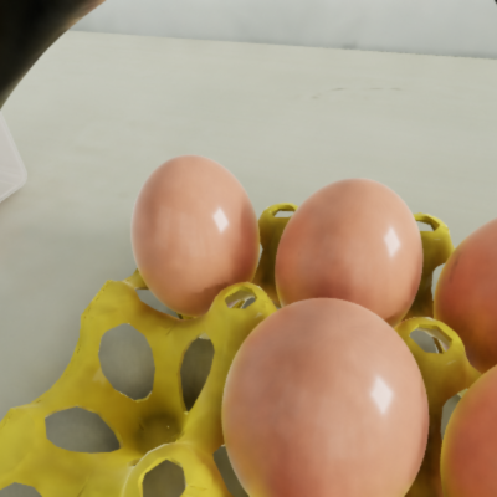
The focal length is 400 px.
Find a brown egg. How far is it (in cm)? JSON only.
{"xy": [215, 213], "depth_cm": 11.0}
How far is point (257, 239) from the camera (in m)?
0.126
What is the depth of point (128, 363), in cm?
15.0
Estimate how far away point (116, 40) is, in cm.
50.2
